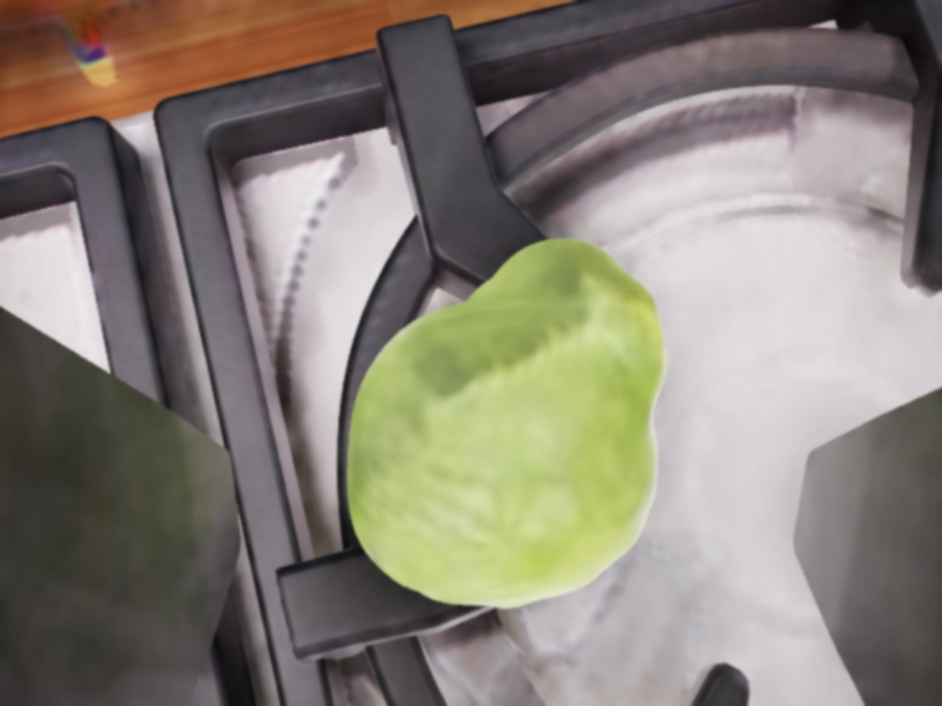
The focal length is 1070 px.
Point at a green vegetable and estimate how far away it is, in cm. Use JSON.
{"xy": [517, 497], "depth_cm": 9.0}
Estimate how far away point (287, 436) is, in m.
0.139
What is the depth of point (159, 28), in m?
0.164
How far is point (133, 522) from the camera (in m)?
0.076
